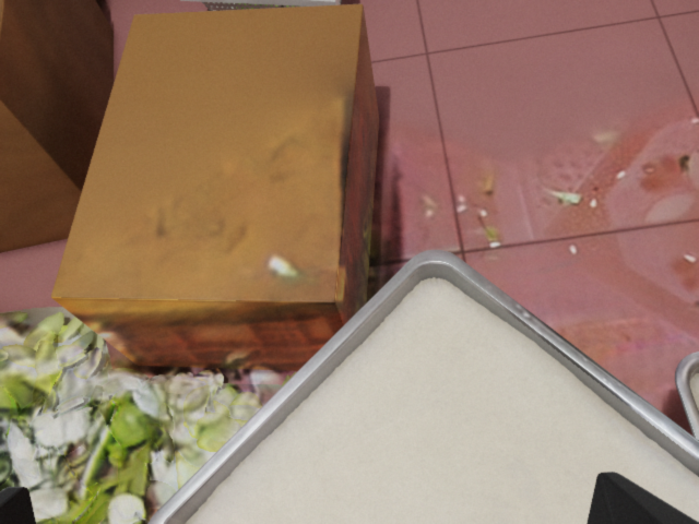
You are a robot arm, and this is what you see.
Prompt: The point at <428, 452> — depth?
Response: Looks like 607 mm.

Prompt: The carton at <203, 236> — depth?
Response: Looks like 800 mm.

Prompt: The point at <664, 337> — depth?
Response: Looks like 928 mm.

Prompt: The point at <620, 385> — depth?
Response: Looks like 590 mm.

Prompt: The point at <222, 284> — depth?
Response: Looks like 768 mm.

Prompt: The point at <658, 48> — depth?
Response: Looks like 1151 mm.

